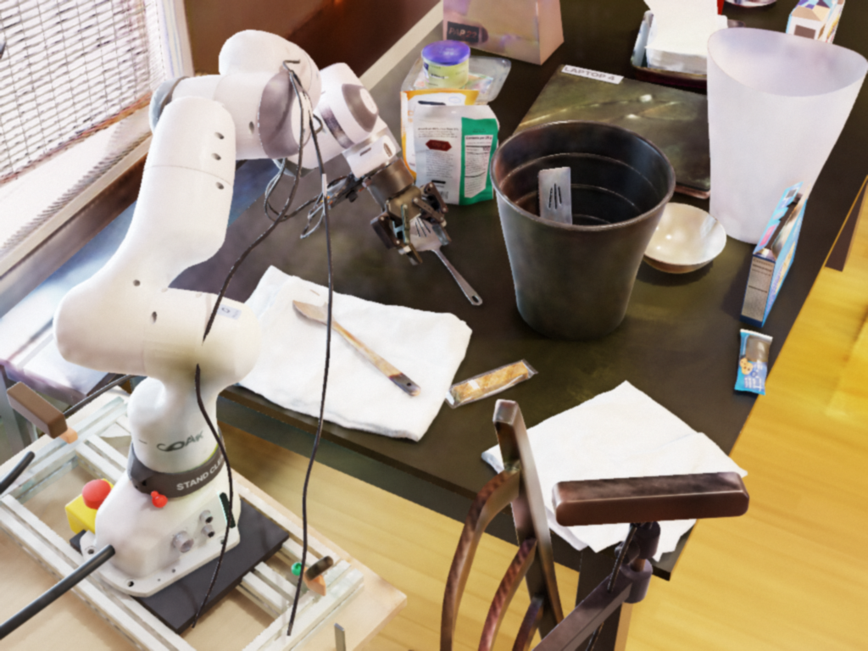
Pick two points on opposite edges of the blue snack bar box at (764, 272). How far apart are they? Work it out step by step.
Actual span ~ 23.3 cm
Edges: (742, 322), (801, 194)
Apparent span = sqrt((801 - 742)**2 + (322 - 194)**2) = 141 px
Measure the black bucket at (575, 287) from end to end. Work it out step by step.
Actual span ~ 33.9 cm
Edges: (570, 119), (614, 328)
Apparent span = sqrt((614 - 570)**2 + (328 - 119)**2) = 214 px
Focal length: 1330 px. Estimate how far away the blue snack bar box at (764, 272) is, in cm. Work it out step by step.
Distance = focal length * actual span / apparent span = 1330 * 23.3 / 141 = 219.8 cm
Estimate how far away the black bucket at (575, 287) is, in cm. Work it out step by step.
Distance = focal length * actual span / apparent span = 1330 * 33.9 / 214 = 210.7 cm
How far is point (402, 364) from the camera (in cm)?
206.5
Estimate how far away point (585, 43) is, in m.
2.782
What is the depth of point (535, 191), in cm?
214.0
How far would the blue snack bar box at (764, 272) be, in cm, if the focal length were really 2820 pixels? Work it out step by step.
Distance = focal length * actual span / apparent span = 2820 * 23.3 / 141 = 466.0 cm
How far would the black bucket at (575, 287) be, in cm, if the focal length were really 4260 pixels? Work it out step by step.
Distance = focal length * actual span / apparent span = 4260 * 33.9 / 214 = 674.8 cm
